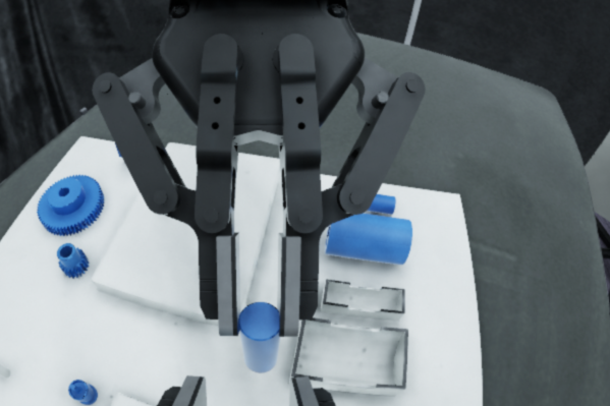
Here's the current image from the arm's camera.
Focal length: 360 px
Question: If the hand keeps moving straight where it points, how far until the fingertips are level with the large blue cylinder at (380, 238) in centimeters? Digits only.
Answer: 10.9

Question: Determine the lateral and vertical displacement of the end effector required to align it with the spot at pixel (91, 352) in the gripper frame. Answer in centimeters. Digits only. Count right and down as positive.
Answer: -10.4, 2.3

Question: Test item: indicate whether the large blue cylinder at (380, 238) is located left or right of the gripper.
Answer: right

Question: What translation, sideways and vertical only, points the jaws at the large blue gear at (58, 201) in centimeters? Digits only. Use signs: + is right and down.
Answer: -15.9, -7.6

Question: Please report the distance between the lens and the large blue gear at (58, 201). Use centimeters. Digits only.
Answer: 26.5

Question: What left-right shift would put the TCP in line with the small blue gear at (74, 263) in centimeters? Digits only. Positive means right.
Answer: -12.8

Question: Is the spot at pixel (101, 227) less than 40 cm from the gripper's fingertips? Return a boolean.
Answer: True

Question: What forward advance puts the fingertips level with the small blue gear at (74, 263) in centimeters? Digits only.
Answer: 11.4

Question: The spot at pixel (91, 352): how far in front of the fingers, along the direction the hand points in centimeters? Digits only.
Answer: 8.5

